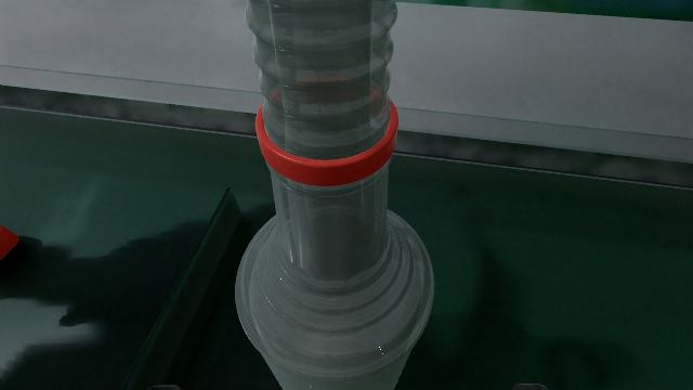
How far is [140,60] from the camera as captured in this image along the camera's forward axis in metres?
0.443

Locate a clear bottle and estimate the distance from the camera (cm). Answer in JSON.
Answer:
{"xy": [334, 288], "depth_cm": 9.7}

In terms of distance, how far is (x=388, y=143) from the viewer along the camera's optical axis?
0.069 meters

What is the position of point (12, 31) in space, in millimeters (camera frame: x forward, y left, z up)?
(493, 455, 222)

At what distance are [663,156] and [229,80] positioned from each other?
43.2cm

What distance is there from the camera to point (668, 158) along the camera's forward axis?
313 millimetres

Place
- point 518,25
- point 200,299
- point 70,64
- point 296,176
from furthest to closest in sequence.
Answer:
point 518,25 → point 70,64 → point 200,299 → point 296,176

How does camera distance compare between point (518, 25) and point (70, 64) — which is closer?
point (70, 64)

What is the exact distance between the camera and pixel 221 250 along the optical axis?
0.271 m

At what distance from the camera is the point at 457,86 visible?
1.329 ft

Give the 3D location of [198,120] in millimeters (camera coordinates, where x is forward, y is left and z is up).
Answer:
(375, 153, 77)

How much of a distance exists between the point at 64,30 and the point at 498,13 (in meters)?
0.611

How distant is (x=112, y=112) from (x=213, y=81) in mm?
111

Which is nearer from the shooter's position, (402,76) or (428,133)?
(428,133)

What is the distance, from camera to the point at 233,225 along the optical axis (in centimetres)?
28.5

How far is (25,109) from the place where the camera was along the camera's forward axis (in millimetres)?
399

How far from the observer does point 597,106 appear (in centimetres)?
38.0

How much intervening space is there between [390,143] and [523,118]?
349 millimetres
